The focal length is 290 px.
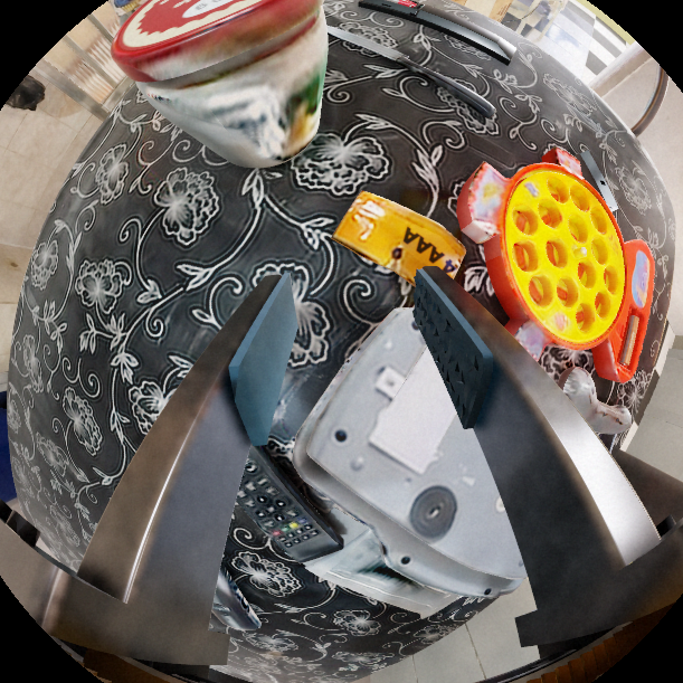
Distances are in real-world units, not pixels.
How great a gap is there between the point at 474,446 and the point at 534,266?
4.97 inches

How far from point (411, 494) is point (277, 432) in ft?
0.356

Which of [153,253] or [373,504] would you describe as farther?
[153,253]

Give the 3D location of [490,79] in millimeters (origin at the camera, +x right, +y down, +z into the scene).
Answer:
(141, -252, 168)

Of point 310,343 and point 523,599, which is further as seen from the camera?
point 523,599

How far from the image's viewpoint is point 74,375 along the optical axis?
19.8cm

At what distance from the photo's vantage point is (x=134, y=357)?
19.4 cm

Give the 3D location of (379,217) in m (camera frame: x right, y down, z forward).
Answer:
(0.024, -0.081, 0.174)

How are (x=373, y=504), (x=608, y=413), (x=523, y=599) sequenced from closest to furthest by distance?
(x=373, y=504) → (x=608, y=413) → (x=523, y=599)

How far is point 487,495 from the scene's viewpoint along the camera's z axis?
126 millimetres

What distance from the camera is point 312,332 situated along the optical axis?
18.9 centimetres

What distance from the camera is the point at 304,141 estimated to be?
0.163 metres

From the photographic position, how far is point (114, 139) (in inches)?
7.08

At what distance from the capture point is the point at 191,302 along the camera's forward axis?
0.623 feet

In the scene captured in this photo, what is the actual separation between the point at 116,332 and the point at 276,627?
1.198ft

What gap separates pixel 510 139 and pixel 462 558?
305 millimetres

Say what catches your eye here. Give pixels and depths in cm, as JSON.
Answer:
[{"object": "knife", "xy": [453, 86], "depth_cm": 16.2}, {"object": "orange battery packet", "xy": [371, 221], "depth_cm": 17.5}, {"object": "black remote", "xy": [293, 515], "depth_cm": 17.4}]

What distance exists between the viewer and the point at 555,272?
158 millimetres
